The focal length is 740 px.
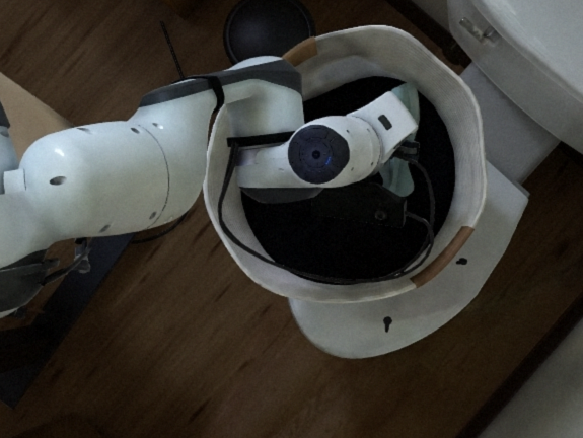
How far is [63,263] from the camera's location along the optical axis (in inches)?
74.21

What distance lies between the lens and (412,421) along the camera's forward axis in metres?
1.80

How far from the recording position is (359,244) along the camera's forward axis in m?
1.22

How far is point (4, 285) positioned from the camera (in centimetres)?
64.4

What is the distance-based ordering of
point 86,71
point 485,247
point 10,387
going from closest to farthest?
point 485,247 < point 10,387 < point 86,71

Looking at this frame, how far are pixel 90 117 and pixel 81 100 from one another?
4.9 centimetres

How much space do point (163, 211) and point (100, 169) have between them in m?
0.09

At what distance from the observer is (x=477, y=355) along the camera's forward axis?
5.936 ft

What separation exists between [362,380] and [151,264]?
604 mm

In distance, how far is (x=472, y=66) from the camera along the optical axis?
58.17 inches

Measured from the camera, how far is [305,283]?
3.781 ft

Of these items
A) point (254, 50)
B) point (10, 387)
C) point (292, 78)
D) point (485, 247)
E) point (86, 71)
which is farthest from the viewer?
point (86, 71)

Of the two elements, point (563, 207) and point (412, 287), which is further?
point (563, 207)

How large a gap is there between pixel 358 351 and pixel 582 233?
76.6 centimetres

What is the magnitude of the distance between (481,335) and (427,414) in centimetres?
23.6

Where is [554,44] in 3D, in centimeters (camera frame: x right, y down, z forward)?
(37.9, -25.2, 106.2)

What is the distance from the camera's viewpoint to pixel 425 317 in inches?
54.71

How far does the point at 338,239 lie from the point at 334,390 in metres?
0.72

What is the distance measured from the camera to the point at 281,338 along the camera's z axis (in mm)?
1839

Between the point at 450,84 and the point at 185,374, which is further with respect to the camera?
the point at 185,374

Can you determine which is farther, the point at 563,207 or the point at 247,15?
the point at 563,207

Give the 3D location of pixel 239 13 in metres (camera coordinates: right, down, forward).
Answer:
(-0.112, -0.447, 1.624)

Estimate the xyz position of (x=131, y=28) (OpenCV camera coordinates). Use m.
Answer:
(-0.413, -0.491, 1.931)
